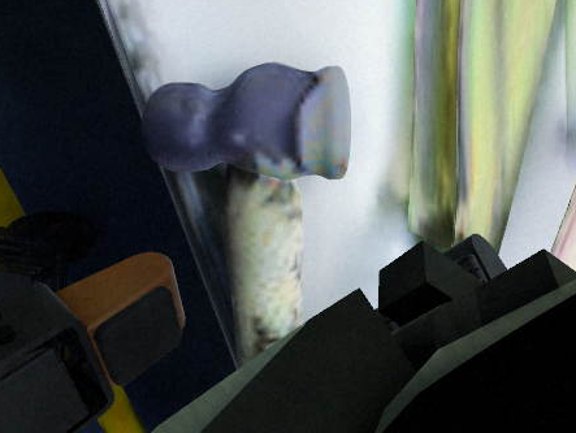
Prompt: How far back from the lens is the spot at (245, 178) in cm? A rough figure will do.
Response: 12

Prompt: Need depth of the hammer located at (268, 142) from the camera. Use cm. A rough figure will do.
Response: 11

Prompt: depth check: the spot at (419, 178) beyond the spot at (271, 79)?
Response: yes

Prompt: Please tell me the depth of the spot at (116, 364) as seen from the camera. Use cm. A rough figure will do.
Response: 11

